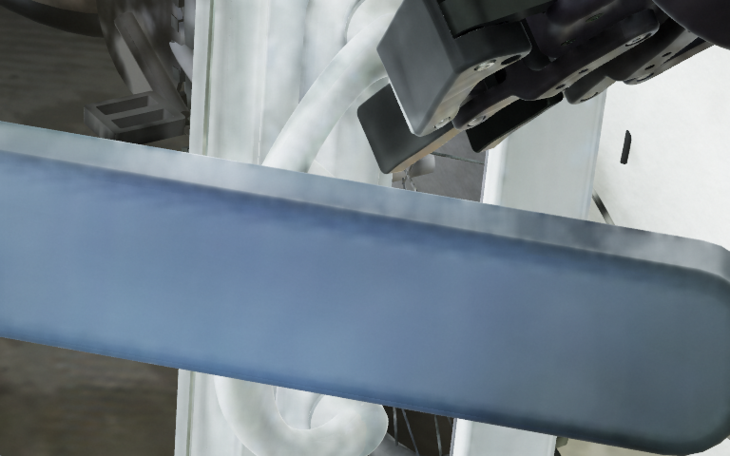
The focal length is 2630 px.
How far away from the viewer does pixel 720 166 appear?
2459 mm

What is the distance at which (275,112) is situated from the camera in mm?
817

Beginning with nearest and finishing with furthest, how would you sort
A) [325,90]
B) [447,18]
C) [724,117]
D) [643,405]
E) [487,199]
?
[643,405]
[447,18]
[325,90]
[487,199]
[724,117]

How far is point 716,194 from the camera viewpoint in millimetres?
2475

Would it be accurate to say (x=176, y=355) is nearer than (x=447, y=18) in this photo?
Yes

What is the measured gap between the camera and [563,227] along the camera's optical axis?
0.426 metres

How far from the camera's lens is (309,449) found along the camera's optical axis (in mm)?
842

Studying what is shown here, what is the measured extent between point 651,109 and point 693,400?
2.131 metres

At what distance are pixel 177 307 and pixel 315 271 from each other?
23 millimetres

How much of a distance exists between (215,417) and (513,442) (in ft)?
0.886

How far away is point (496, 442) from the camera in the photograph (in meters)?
1.123

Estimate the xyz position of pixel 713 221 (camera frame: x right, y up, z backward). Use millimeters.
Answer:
(329, 6, -2488)

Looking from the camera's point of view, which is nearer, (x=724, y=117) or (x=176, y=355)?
(x=176, y=355)

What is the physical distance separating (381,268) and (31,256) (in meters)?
0.056

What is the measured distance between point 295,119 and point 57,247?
0.357 metres

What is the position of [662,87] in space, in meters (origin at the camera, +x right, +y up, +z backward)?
(0.282, 0.133, -2.501)

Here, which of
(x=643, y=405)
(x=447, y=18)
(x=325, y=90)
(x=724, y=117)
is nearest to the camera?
(x=643, y=405)

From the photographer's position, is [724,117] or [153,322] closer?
[153,322]

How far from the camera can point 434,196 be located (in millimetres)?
437

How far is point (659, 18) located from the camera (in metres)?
0.699

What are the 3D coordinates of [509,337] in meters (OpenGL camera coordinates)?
(0.023, -0.017, -0.410)

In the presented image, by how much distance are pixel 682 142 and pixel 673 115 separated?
2.8 cm

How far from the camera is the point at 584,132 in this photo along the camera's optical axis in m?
1.060
